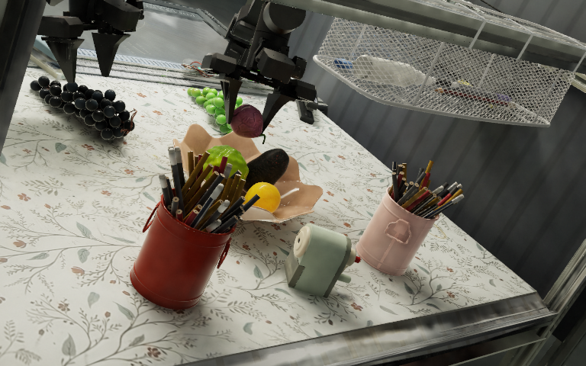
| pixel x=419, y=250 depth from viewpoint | 140 cm |
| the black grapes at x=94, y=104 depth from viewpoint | 121 cm |
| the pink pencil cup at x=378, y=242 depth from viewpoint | 125 cm |
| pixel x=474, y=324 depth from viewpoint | 129 cm |
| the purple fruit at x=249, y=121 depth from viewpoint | 125 cm |
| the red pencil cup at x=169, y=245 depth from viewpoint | 90 cm |
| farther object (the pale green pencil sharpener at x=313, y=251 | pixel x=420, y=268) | pixel x=420, y=268 |
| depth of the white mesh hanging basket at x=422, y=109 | 83 cm |
